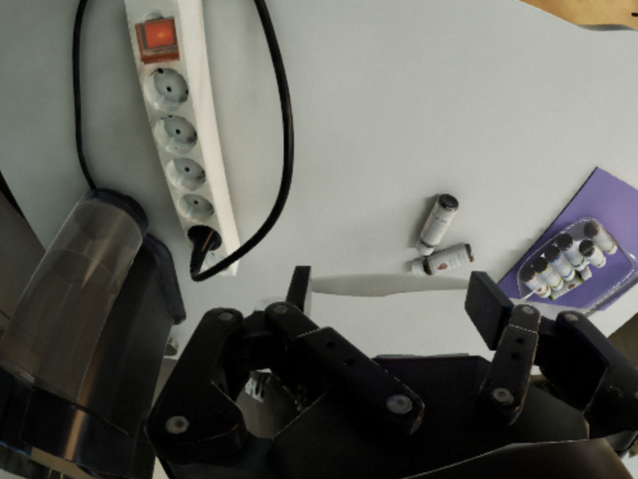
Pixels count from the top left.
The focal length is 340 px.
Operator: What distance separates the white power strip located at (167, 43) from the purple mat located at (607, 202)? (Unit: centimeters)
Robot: about 50 centimeters
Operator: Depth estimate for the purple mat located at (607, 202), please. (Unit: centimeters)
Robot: about 32 centimeters
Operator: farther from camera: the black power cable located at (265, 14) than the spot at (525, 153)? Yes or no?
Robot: no
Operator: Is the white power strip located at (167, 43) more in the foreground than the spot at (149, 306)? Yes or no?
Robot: yes
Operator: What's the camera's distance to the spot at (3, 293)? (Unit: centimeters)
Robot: about 70 centimeters
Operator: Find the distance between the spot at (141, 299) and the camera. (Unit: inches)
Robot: about 16 inches
